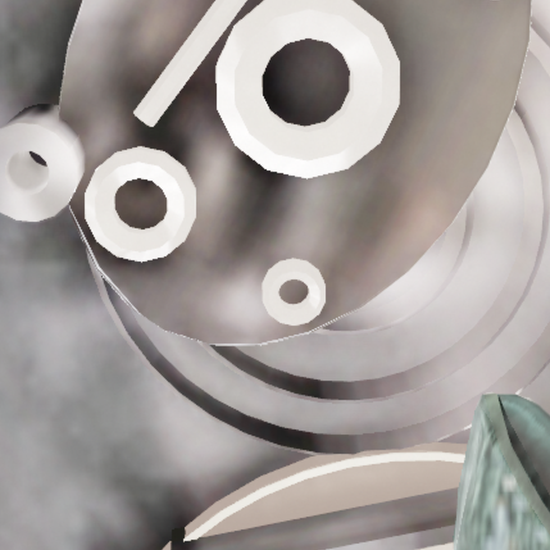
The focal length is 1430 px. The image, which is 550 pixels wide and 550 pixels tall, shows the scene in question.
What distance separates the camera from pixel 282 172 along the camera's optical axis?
17.2cm

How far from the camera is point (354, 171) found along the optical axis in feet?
0.586

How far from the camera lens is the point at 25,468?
197 millimetres

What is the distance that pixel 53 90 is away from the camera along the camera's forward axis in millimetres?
185

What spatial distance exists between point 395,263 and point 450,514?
3.3 centimetres

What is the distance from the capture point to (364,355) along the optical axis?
0.194m

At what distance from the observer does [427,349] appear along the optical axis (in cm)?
19.4

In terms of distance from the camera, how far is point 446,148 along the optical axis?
178 millimetres

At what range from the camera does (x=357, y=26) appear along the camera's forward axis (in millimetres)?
168

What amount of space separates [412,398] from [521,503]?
107 millimetres

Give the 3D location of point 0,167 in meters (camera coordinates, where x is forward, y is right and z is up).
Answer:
(0.164, -0.032, 0.013)

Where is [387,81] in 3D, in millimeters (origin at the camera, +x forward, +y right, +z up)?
(170, 13, 23)

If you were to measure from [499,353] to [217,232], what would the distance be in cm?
4.3

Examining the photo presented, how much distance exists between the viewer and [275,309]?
178 millimetres

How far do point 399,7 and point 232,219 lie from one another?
0.033 metres

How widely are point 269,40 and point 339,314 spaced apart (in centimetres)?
3.6

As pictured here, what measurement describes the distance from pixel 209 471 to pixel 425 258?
41 millimetres

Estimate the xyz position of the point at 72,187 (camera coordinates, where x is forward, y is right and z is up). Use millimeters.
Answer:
(165, -24, 10)
